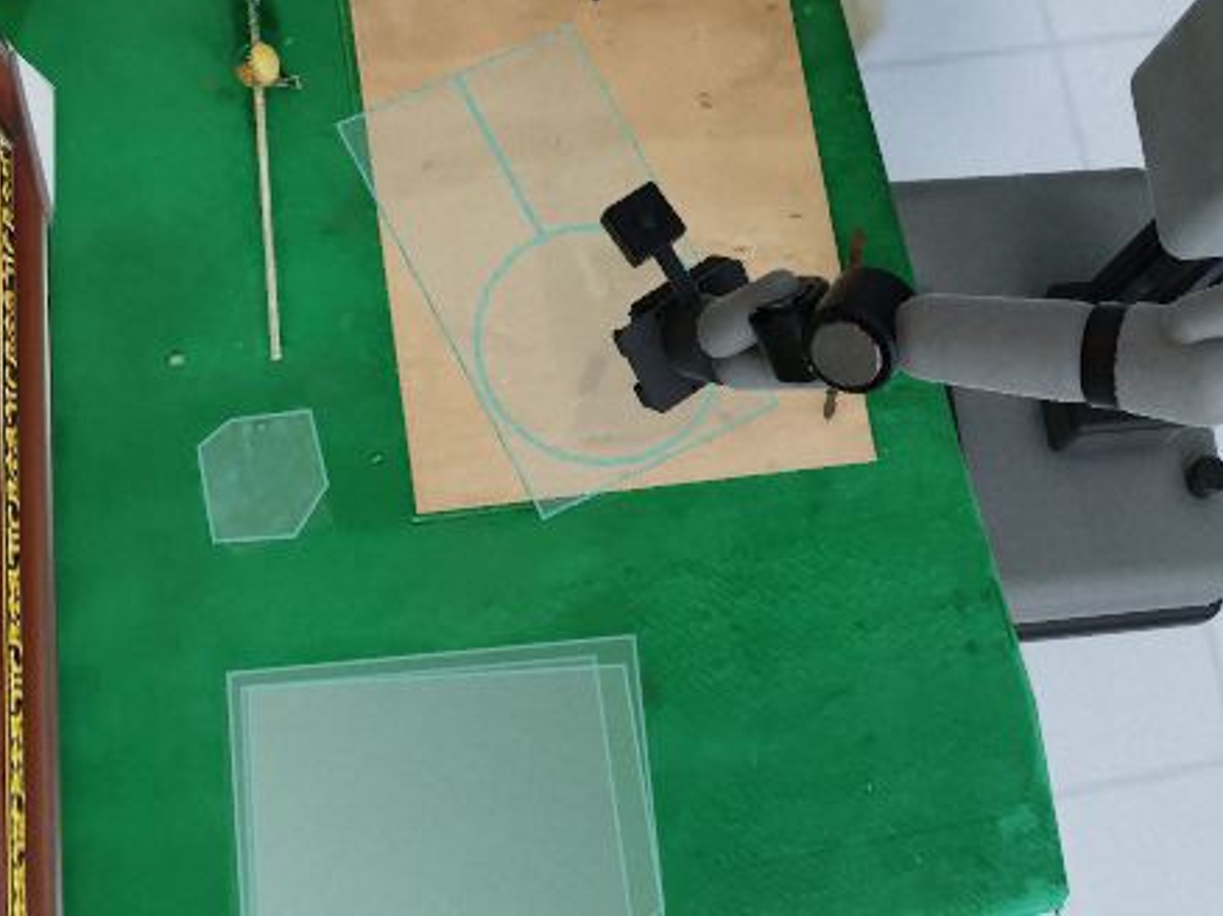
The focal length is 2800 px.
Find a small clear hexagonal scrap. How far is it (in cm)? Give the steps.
Position in the image: (252, 501)
Opposite edges: (203, 486), (326, 469)
Size in pixels = sqrt((326 - 203)**2 + (486 - 469)**2) = 124 px
Actual size ~ 8.7 cm
Distance = focal length * actual size / size in pixels = 2800 * 8.7 / 124 = 196.5 cm
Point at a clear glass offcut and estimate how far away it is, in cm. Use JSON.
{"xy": [738, 409], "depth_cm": 207.4}
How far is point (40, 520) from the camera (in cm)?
191.2
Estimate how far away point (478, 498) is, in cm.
201.4
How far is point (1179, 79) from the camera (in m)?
2.163
